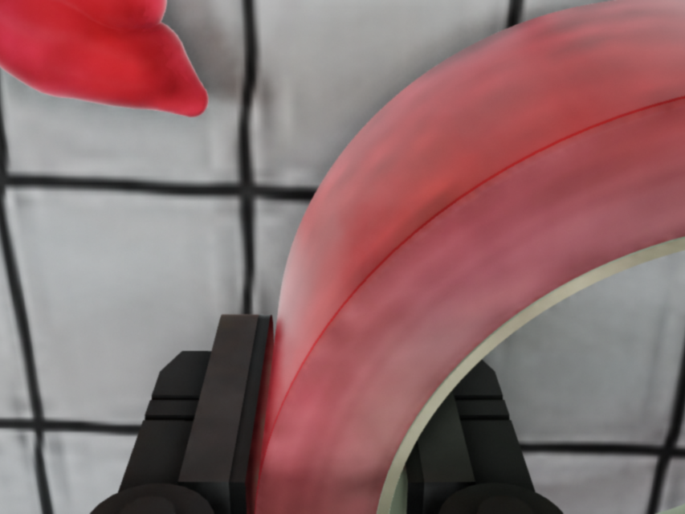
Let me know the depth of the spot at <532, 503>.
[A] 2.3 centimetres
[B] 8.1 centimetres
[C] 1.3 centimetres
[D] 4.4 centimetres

B

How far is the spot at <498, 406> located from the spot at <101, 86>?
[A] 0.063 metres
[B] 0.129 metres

A

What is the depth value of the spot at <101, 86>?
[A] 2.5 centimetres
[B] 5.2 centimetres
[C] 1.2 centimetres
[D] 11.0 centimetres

D

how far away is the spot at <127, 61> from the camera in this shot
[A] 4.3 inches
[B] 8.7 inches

A

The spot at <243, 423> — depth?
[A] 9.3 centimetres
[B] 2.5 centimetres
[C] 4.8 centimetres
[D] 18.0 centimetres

A

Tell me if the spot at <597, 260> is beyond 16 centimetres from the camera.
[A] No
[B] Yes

A

